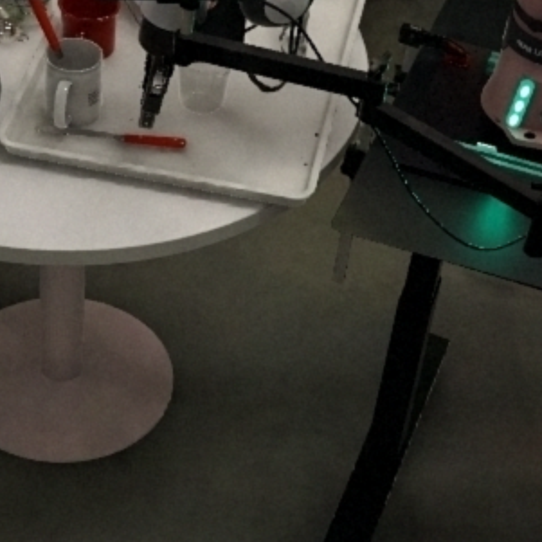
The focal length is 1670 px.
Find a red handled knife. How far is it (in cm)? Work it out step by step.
Position in the image: (126, 137)
Edge pixels: (36, 130), (187, 143)
Size in the image = √((187 - 36)² + (143 - 130)²) = 152 px
Real size ≈ 21.1 cm
Distance from the camera = focal length · real size / size in the image = 1670 · 21.1 / 152 = 231.8 cm
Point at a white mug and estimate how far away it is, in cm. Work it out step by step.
Position in the image: (83, 81)
Edge pixels: (73, 38), (73, 127)
Size in the image = 127 - 38 = 89 px
Real size ≈ 12.5 cm
Distance from the camera = focal length · real size / size in the image = 1670 · 12.5 / 89 = 234.6 cm
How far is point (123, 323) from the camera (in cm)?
308.8
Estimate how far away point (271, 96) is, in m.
2.424
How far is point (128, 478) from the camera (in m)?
2.843
